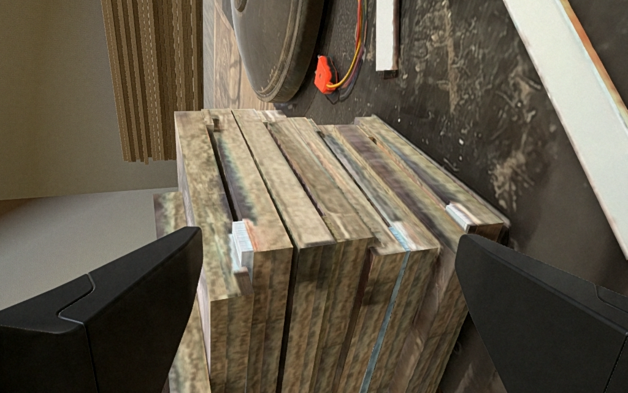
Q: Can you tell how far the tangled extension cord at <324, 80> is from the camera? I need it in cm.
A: That's 49.1 cm.
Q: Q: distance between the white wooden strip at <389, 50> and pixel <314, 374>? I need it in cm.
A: 27.3 cm or so.
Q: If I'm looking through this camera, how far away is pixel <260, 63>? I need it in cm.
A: About 60.7 cm from the camera.
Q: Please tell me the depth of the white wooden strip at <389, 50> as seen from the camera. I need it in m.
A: It's 0.370 m away.
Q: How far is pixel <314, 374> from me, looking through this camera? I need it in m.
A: About 0.301 m from the camera.
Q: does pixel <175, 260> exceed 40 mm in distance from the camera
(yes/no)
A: yes
